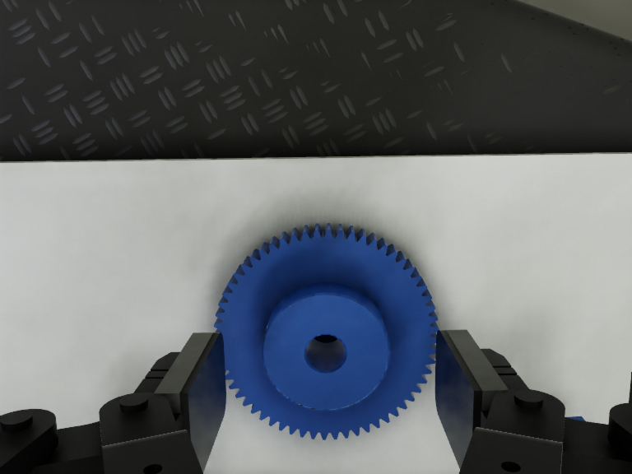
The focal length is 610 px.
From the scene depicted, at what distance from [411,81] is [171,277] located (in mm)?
88

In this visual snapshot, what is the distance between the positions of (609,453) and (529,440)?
2.4 centimetres

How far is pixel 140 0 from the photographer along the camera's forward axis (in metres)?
0.168

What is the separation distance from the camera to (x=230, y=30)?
0.555 feet

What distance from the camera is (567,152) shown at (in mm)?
175

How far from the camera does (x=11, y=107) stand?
175 millimetres

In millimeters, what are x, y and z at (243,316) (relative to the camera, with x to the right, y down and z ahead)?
(-20, 22, 169)

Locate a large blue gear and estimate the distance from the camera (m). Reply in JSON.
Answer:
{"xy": [372, 353], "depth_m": 0.160}

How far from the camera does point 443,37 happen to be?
16.8 centimetres

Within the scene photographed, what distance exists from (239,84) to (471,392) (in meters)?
0.105

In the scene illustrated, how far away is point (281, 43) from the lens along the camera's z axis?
0.557 ft

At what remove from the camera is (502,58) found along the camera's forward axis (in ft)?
0.554

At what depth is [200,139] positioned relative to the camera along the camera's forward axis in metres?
0.176

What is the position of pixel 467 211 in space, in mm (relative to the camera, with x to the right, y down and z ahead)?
(43, -7, 172)

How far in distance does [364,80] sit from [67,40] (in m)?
0.084
